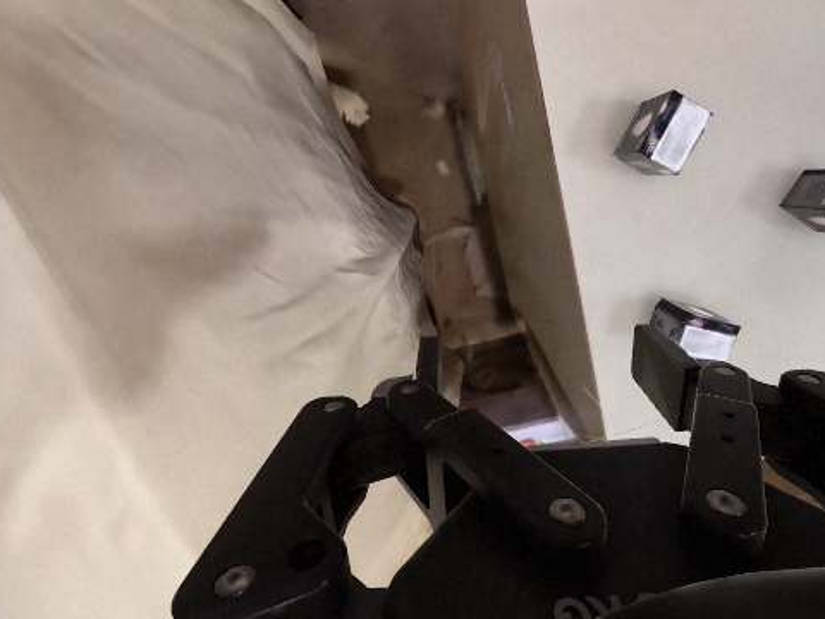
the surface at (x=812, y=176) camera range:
15.8 inches
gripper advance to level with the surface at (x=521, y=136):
15.2 inches
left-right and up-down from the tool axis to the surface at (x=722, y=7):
right: 7.8 inches, up: 7.3 inches
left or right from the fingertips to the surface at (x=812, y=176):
right
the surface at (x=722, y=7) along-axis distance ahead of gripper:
10.6 inches
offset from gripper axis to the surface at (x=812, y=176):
right: 11.5 inches, up: 2.0 inches
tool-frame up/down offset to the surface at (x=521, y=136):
up: 3.4 inches
